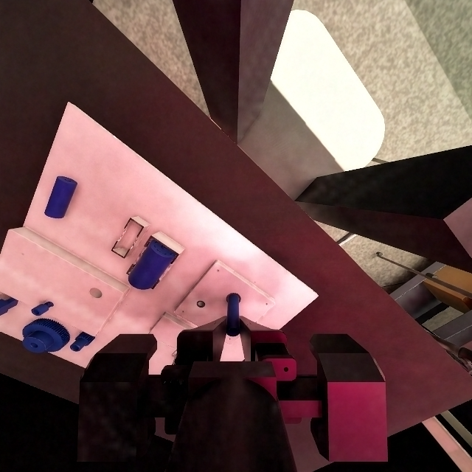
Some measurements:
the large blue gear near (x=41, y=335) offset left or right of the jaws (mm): 300 to the left
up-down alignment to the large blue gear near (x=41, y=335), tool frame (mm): 45 down
